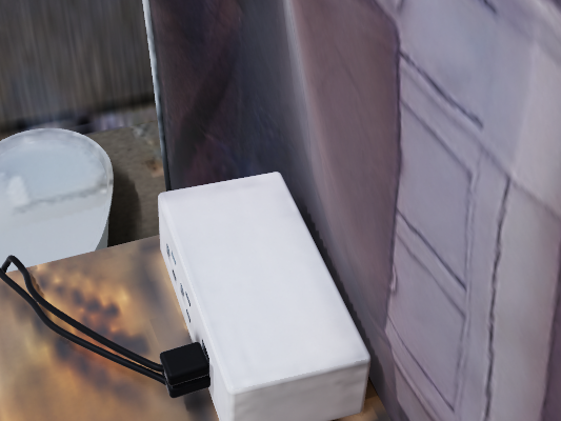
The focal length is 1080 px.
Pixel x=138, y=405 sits fifty-four centimetres from the camera.
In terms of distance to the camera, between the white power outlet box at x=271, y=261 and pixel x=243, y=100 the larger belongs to pixel x=243, y=100.
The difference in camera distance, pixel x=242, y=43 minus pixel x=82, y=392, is ten centimetres.
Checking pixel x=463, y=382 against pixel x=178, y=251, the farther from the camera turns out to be pixel x=178, y=251.
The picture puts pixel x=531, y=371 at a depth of thirty-six centimetres.
